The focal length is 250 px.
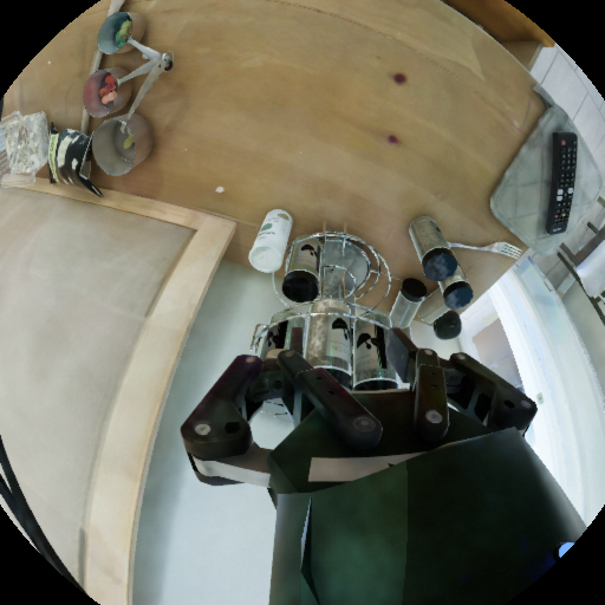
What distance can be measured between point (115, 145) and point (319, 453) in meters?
0.437

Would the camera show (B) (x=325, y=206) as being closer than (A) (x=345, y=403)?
No

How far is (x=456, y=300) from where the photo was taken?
0.985ft

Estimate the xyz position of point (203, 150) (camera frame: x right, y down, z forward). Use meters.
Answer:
(-0.128, -0.198, 0.268)

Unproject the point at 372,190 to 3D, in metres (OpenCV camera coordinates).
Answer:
(0.091, -0.144, 0.293)

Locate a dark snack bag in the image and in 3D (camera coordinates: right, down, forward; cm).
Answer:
(63, 164), at (-35.7, -20.5, 20.9)

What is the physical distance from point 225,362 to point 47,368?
0.785 ft

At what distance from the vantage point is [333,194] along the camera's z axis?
305 millimetres

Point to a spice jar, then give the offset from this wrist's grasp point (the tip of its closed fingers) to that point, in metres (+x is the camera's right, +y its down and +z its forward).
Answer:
[425,235], offset (0.126, -0.108, 0.112)

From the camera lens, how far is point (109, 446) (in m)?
0.151

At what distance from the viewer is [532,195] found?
0.226 metres

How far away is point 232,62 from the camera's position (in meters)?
0.179

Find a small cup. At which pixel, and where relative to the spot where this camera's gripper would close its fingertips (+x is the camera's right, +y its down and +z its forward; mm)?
(97, 112), offset (-308, -283, 18)

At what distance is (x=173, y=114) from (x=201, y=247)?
18.8 cm

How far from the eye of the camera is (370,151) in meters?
0.254

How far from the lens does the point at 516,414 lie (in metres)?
0.065

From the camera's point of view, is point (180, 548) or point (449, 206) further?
point (449, 206)

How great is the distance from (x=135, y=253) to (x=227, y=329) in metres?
0.178

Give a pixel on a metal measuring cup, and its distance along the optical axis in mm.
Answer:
(108, 157), 242 mm

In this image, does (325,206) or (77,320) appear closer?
(77,320)

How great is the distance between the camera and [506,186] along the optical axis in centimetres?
23.3
